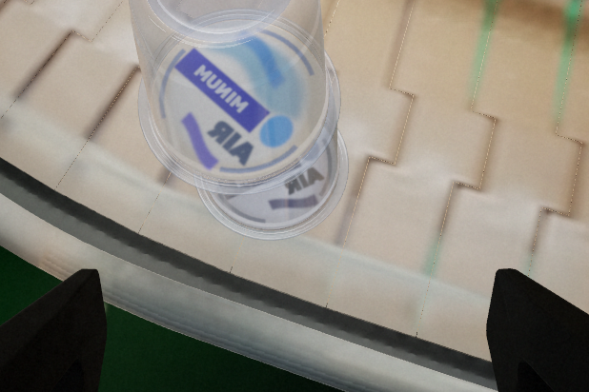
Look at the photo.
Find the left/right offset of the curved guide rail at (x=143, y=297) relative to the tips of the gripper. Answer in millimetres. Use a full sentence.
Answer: Measured left/right from the fingertips, the curved guide rail at (x=143, y=297) sits 48 millimetres left.
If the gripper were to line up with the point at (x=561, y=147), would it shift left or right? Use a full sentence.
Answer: The side of the gripper that the point at (x=561, y=147) is on is the right.
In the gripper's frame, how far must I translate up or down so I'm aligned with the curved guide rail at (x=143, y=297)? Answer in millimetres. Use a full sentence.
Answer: The up/down move of the end effector in its own frame that lines it up with the curved guide rail at (x=143, y=297) is 83 millimetres down.
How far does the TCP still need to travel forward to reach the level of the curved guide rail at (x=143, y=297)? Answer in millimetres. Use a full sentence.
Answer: The along-axis distance from the fingertips to the curved guide rail at (x=143, y=297) works out to 93 millimetres.
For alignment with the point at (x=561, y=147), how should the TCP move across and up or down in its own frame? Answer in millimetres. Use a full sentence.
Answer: In the gripper's frame, pointing the fingers straight at the point at (x=561, y=147) calls for a shift of 124 millimetres right and 70 millimetres down.
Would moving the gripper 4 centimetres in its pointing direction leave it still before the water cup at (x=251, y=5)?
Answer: yep
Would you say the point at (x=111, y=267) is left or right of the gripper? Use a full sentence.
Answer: Relative to the gripper, the point at (x=111, y=267) is on the left.
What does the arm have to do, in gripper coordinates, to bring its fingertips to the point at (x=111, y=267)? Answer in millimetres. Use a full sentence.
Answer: Measured from the fingertips in the end effector's frame, the point at (x=111, y=267) lies 60 millimetres left, 77 millimetres down and 101 millimetres forward.
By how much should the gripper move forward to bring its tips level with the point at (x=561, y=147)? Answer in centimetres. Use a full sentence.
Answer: Along the gripper's pointing direction, the point at (x=561, y=147) lies ahead of the fingertips by 17.9 centimetres.
